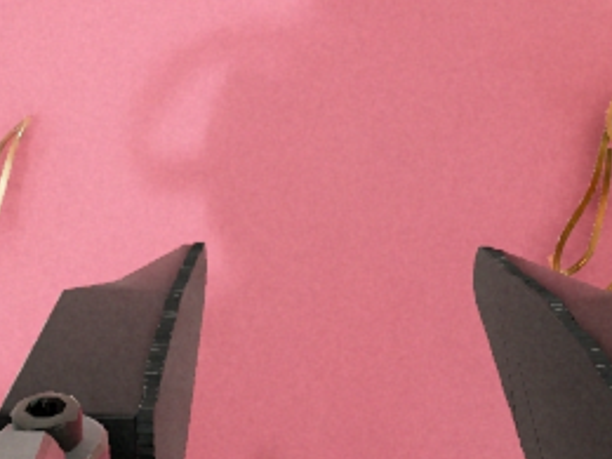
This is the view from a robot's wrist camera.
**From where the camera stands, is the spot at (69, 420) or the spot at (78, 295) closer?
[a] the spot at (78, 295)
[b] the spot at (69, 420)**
b

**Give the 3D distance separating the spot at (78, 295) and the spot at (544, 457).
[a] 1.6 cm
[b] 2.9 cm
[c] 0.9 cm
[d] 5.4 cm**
d

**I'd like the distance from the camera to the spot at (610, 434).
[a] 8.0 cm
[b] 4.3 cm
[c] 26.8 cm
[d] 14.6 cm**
a

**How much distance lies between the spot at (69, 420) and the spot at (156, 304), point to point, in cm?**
2.9 cm

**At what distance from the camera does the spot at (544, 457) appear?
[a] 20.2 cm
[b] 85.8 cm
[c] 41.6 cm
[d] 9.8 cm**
d

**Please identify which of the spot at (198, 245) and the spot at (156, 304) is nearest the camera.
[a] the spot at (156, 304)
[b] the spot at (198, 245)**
a

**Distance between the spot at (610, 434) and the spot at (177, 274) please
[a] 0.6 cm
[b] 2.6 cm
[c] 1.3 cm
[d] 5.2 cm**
d

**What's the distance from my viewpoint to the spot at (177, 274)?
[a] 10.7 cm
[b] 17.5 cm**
a

